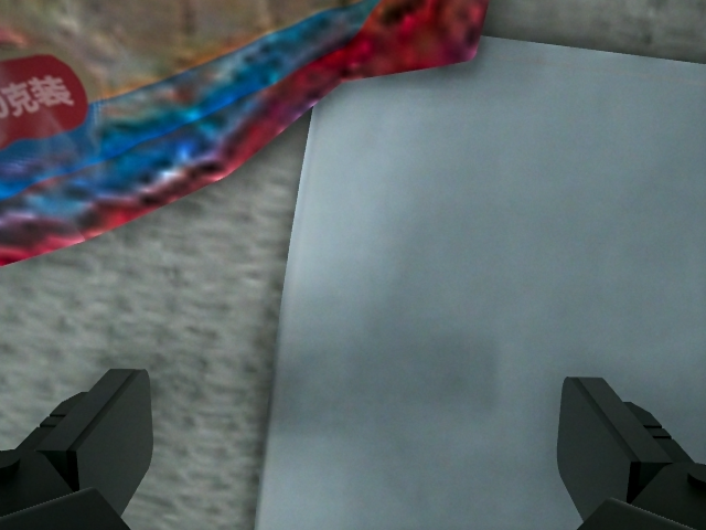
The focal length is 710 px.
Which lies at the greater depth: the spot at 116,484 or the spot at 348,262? the spot at 348,262
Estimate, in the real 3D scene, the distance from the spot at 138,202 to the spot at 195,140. ~0.016 m
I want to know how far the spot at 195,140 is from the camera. ~0.133 m
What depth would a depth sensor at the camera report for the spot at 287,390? ~0.168 m
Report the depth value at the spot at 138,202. ~0.133 m
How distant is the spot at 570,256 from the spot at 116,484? ~0.105 m
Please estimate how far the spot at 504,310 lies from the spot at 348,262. ~0.038 m
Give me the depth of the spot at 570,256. ~0.159 m
